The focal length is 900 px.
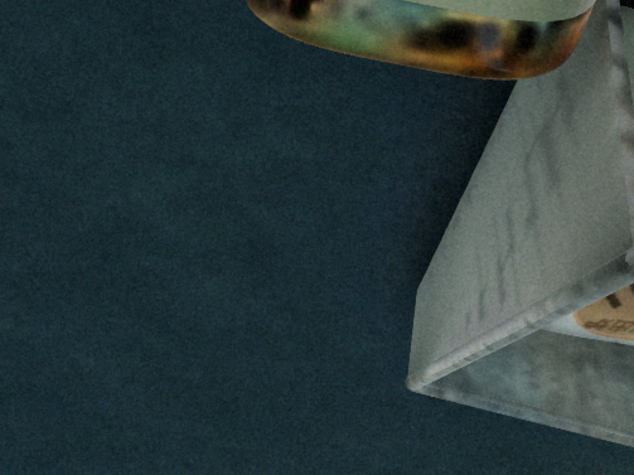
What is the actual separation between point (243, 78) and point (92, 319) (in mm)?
127

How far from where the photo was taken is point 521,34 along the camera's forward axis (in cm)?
14.1

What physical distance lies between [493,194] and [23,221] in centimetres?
15.6

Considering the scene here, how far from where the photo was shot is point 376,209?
10.15 inches

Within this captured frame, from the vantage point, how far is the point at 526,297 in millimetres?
159

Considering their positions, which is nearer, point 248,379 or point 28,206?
point 28,206

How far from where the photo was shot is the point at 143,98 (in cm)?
24.2

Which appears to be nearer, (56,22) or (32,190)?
(56,22)

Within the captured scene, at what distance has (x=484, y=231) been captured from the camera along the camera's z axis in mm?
206

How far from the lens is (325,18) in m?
0.144

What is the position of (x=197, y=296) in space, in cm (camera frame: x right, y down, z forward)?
(-4.0, 2.0, 29.9)

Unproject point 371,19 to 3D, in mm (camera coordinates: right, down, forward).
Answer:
(9, -35, 143)

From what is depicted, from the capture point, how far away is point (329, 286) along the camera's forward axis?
28.5cm

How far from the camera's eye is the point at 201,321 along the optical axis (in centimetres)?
30.9

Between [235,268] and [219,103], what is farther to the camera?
[235,268]

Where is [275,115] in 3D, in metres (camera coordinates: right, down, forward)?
(-0.011, -0.033, 0.239)

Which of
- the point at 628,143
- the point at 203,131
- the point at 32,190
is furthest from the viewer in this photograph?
the point at 32,190

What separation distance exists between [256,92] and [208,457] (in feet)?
0.637

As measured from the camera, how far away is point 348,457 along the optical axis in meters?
0.357

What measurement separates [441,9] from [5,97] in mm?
153

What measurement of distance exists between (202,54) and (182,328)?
0.117m

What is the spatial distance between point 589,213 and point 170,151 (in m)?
0.144

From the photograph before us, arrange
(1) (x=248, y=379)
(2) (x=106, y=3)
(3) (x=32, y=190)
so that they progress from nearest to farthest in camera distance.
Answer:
1. (2) (x=106, y=3)
2. (3) (x=32, y=190)
3. (1) (x=248, y=379)
